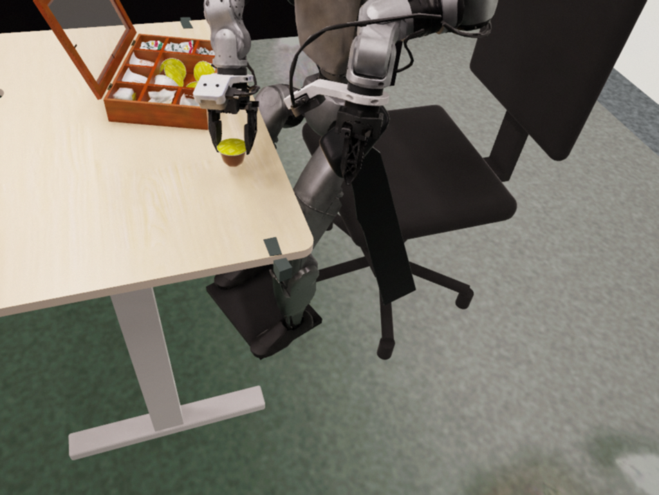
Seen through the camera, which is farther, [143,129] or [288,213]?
[143,129]

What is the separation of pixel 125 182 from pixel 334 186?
1.363 feet

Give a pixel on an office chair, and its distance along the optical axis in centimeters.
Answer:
(580,53), 117.0 centimeters

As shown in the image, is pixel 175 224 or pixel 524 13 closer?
pixel 175 224

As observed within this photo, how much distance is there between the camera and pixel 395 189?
1363mm

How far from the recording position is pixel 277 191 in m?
0.993

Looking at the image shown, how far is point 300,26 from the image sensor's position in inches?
43.75

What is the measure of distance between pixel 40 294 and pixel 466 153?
42.74 inches

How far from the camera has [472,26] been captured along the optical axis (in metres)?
0.768

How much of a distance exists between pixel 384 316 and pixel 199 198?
0.797m

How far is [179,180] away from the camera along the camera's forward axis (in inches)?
39.04

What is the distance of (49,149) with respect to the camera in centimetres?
101.6

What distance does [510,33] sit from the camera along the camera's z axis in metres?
1.369

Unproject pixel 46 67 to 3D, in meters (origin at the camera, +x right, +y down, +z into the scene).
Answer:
(-0.607, -0.385, 1.194)

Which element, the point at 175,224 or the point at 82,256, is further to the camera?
the point at 175,224

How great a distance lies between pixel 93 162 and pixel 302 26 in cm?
47.7

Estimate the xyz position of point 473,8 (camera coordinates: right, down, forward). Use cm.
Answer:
(19.3, -32.1, 74.9)

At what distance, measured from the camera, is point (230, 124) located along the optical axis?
1114 millimetres
